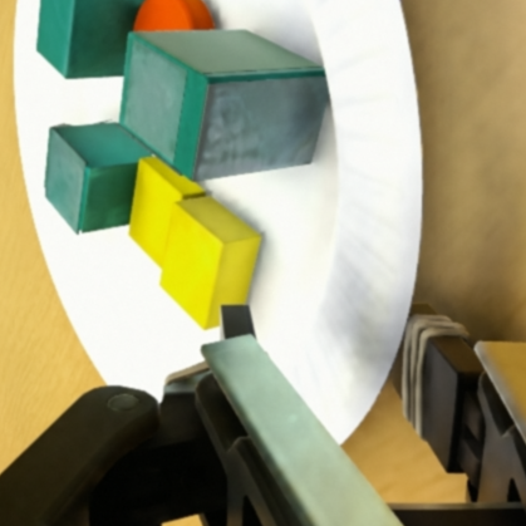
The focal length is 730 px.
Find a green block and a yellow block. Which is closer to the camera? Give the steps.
Green block: pixel (82, 198), depth ≈ 25.3 cm
Yellow block: pixel (206, 231), depth ≈ 21.7 cm
Comparison: 21.7 < 25.3
Closer: yellow block
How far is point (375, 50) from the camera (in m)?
0.149
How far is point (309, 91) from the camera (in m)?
0.184
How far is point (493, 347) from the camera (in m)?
0.120
